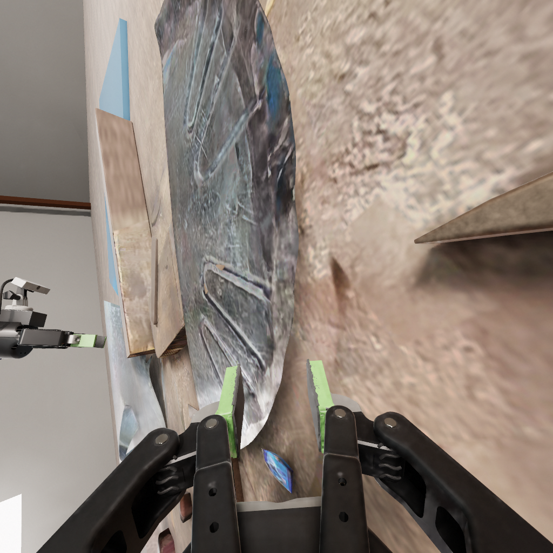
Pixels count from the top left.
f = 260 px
depth of the half round metal sheet at 257,220 (cm):
20.5
distance from the spot at pixel 356,7 to the thin flat bar at 154,290 (cm):
48.2
depth to the thin flat bar at 154,290 (cm):
50.3
d(the hammer at 508,218, the light blue panel at 118,89) (cm):
114.2
camera depth of the small silver metal offcut at 126,430 (cm):
105.8
closer one (the small blue fragment at 276,460, the hammer at 508,218):
hammer
the wooden plank at 132,281 or the light blue panel at 118,89 in front:
wooden plank
